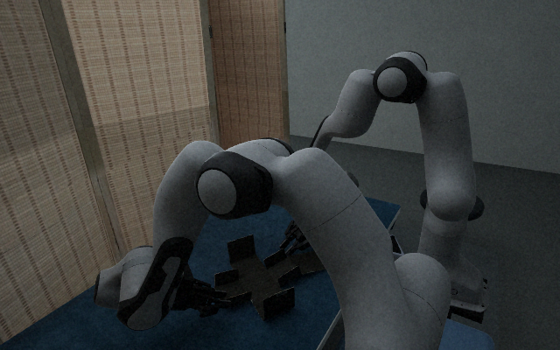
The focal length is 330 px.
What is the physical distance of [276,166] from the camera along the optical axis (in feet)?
1.602

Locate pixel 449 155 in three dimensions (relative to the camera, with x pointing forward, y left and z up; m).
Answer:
(0.790, -0.410, 0.048)

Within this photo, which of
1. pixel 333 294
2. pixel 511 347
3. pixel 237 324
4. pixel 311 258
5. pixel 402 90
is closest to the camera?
pixel 402 90

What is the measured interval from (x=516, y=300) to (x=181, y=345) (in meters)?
1.902

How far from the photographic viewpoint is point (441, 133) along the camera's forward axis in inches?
30.84

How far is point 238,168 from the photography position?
0.453m

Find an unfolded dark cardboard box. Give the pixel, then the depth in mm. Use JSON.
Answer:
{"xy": [244, 261], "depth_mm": 1148}

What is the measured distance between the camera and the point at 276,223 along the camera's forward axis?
4.473 ft

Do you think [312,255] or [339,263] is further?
[312,255]

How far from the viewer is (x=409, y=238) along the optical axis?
94.70 inches

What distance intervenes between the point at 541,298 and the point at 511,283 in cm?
15.4

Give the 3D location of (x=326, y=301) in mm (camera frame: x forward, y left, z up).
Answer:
(976, -140, -379)

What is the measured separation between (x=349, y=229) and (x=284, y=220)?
93.8 cm

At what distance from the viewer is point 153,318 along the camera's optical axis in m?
0.657

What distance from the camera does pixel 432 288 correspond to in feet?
1.604

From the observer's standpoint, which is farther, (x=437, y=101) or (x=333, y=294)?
(x=333, y=294)

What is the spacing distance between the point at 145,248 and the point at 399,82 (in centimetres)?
68.4

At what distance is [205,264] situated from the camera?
1.147 metres
